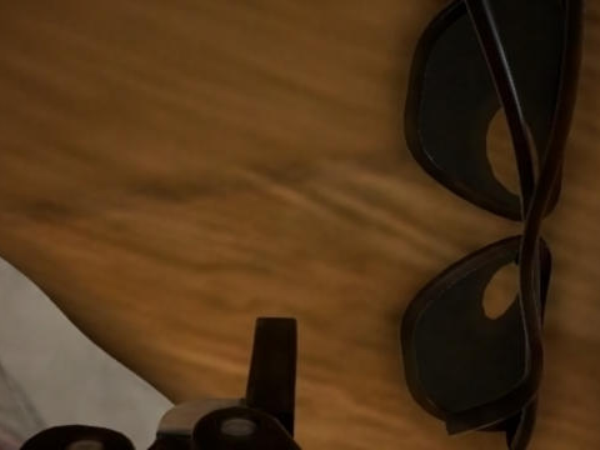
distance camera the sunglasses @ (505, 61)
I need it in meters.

Close to 0.196 m.

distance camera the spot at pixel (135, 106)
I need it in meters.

Close to 0.221 m.

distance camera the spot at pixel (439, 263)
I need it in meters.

Close to 0.243 m.

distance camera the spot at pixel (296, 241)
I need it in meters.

Close to 0.240 m.

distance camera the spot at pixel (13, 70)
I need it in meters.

Close to 0.217 m.

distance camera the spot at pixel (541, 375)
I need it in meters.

Close to 0.232 m.

